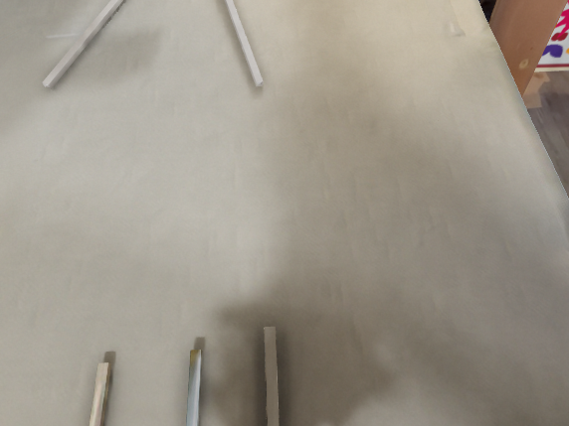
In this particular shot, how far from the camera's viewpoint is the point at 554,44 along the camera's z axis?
1519 millimetres

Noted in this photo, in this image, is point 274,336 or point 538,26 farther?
point 538,26

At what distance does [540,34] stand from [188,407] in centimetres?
140.4

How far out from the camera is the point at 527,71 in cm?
124.1

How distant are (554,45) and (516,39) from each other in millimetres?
492

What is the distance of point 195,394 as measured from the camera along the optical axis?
198 mm

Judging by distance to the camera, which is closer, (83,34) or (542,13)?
(83,34)

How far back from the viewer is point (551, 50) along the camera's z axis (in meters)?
1.539

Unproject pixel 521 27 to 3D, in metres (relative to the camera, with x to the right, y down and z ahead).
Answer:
(0.671, -0.527, 1.162)

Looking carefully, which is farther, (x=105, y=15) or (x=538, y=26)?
(x=538, y=26)

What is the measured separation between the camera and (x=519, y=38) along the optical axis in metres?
1.182

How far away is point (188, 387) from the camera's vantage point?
0.199 metres

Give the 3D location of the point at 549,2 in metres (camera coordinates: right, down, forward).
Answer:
(0.737, -0.586, 1.139)

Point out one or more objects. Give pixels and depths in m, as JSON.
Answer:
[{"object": "thin beige strip", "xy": [102, 376], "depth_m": 0.200}]

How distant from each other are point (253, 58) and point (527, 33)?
1206mm

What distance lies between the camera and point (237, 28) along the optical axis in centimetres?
31.1

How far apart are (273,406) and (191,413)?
0.132 ft

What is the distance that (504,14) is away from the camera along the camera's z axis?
112.1cm
